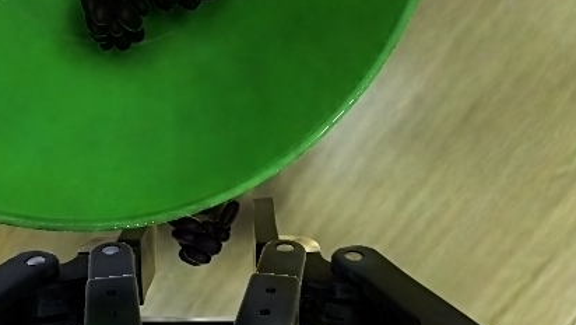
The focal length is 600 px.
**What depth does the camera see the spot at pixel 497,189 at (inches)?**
8.8 in

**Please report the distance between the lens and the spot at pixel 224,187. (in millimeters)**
138 mm

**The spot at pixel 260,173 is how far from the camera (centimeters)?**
13.5 cm

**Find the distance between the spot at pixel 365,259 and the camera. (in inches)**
6.3 in

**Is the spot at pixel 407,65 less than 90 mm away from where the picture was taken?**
Nope

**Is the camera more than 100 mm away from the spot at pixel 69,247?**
Yep

